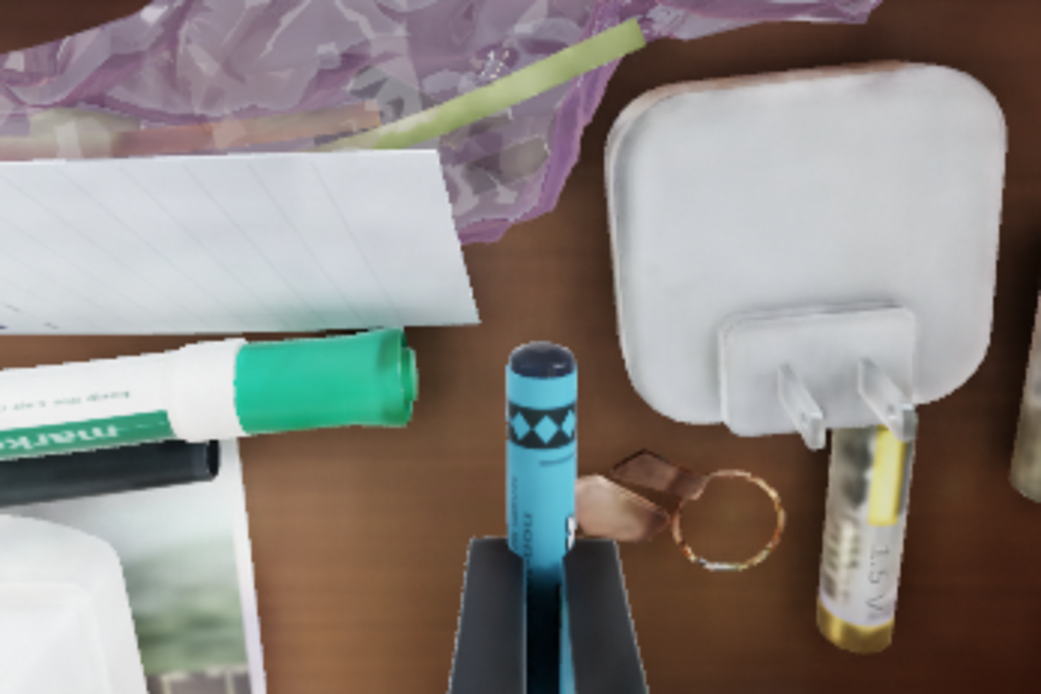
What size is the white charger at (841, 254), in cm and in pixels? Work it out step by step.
Real size ≈ 6.1 cm
Endpoints: (613, 271), (998, 243)
Apparent size = √((998 − 613)² + (271 − 243)²) = 386 px
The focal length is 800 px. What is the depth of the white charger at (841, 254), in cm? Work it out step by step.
Distance = focal length × real size ÷ apparent size = 800 × 6.1 ÷ 386 = 12.6 cm
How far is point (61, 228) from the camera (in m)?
0.104
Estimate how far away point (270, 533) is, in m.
0.165
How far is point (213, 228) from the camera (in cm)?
10.5
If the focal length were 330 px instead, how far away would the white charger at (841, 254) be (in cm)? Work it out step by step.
Distance = focal length × real size ÷ apparent size = 330 × 6.1 ÷ 386 = 5.2 cm
